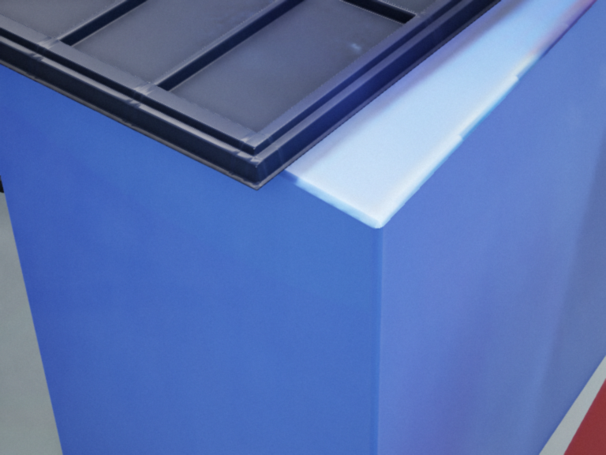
pixel (582, 114) range from camera - 1011 millimeters.
dist pixel (297, 147) to pixel (233, 55) - 108 millimeters.
range offset pixel (192, 361) behind pixel (297, 147) - 201 millimeters.
camera range to pixel (407, 24) - 880 millimeters.
est. distance pixel (192, 361) to pixel (556, 155) - 323 millimeters.
